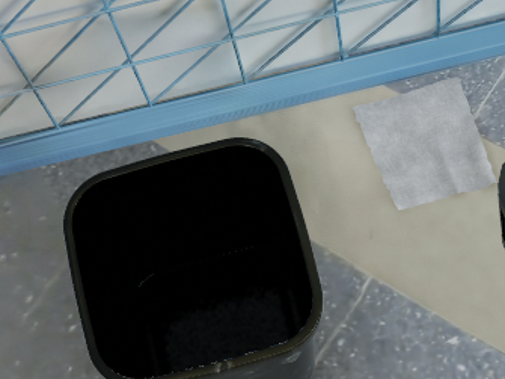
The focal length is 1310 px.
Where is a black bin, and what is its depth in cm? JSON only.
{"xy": [231, 230], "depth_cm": 140.3}
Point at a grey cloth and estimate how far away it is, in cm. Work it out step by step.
Pixel: (412, 127)
Edge pixels: (375, 162), (476, 128)
Apparent size = sqrt((476 - 375)^2 + (162 - 128)^2) = 107 px
Actual size: about 11.8 cm
Distance from the camera = focal length * actual size / apparent size = 1310 * 11.8 / 107 = 144.5 cm
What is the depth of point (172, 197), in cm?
130.7
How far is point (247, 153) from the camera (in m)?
1.248
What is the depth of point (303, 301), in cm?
131.8
